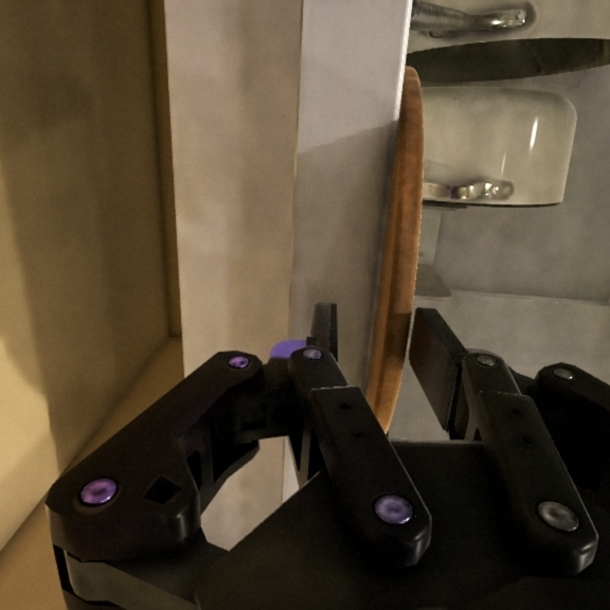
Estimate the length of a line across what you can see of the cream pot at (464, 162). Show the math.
Real span: about 12.4 cm
Opposite edges: (496, 207), (499, 86)
Span in pixels = sqrt((499 - 496)^2 + (207 - 86)^2) = 121 px
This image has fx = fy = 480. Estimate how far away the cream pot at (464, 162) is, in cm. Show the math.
Distance from the camera = focal length * real span / span in pixels = 480 * 12.4 / 121 = 49.2 cm
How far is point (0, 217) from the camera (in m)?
0.23
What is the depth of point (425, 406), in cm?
96.5
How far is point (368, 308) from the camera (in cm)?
20.1
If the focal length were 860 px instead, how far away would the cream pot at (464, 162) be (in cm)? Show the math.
Distance from the camera = focal length * real span / span in pixels = 860 * 12.4 / 121 = 88.1 cm
